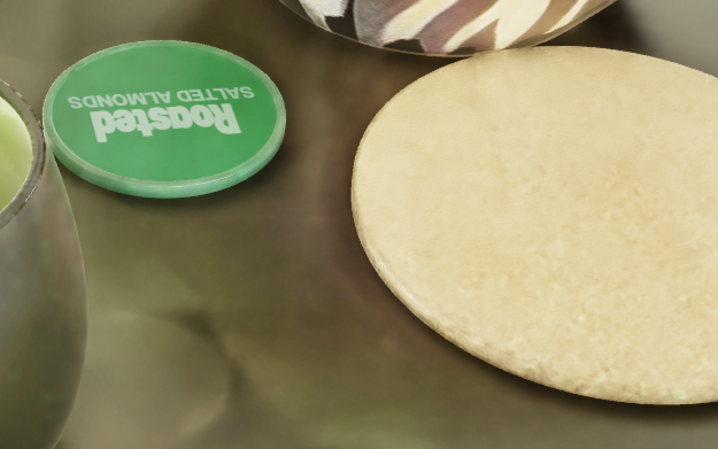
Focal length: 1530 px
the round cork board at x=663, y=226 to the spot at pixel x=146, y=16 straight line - 8.8 in.
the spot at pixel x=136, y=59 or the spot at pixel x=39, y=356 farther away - The spot at pixel x=136, y=59.
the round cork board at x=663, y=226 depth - 20.7 in.
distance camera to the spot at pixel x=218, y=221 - 20.5 in.
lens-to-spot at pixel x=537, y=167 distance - 21.4 in.
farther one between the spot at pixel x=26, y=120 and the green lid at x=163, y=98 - The green lid at x=163, y=98.
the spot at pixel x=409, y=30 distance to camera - 22.7 in.
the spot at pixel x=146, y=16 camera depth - 24.0 in.
